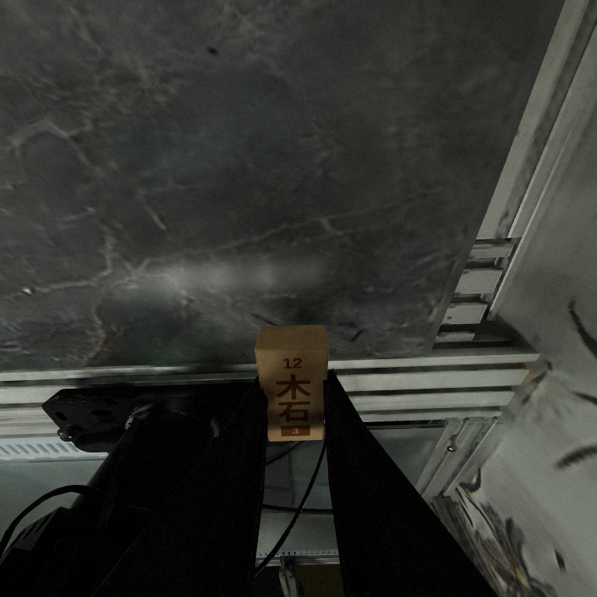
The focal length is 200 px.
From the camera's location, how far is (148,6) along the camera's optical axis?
0.083 metres

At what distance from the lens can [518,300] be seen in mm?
188

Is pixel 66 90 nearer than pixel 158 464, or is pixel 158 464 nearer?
pixel 66 90

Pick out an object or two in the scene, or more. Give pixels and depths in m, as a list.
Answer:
- small wooden block (280, 347): 0.075 m

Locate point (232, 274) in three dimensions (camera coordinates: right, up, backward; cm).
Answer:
(-4.5, 1.6, -13.8)

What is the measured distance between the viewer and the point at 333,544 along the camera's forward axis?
1.197 feet

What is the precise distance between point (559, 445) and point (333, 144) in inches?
11.29

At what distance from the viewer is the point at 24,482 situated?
9.71 inches

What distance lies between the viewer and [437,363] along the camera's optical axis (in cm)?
17.8

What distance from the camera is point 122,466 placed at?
111mm

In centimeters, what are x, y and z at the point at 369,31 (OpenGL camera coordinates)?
(3.1, 11.5, -8.7)

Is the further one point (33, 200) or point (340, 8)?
point (33, 200)

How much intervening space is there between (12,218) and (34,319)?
0.078 meters

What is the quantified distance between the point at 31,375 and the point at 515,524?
1.578 feet

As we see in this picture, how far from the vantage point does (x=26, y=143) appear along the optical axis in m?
0.103

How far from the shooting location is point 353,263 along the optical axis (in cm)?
13.5

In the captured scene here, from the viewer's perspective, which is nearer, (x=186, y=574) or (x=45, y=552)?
(x=186, y=574)

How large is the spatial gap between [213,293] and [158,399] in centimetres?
9.7
